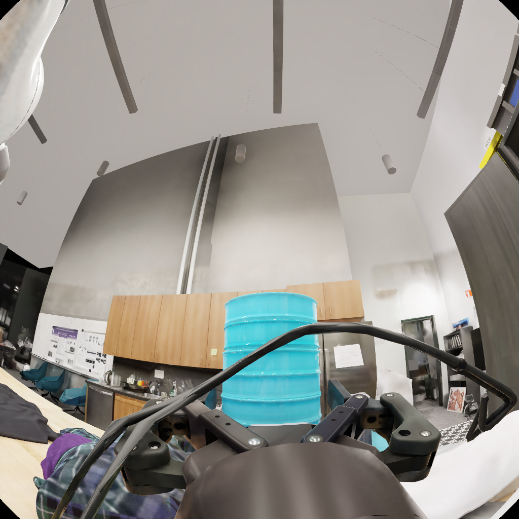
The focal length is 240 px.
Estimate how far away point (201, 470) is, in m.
0.065
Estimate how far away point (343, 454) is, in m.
0.048
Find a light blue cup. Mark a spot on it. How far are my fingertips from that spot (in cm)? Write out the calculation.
Where the fingertips would meet: pixel (272, 387), depth: about 17.7 cm
Light blue cup: pixel (255, 308), depth: about 15.7 cm
Ahead = object depth - fingertip depth = 15.7 - 17.7 = -2.0 cm
Right of the fingertips: about -1.3 cm
Down from the fingertips: about -7.1 cm
Distance = sqrt(ahead^2 + right^2 + down^2) = sqrt((-2.0)^2 + (-1.3)^2 + (-7.1)^2) = 7.5 cm
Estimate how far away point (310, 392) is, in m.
0.138
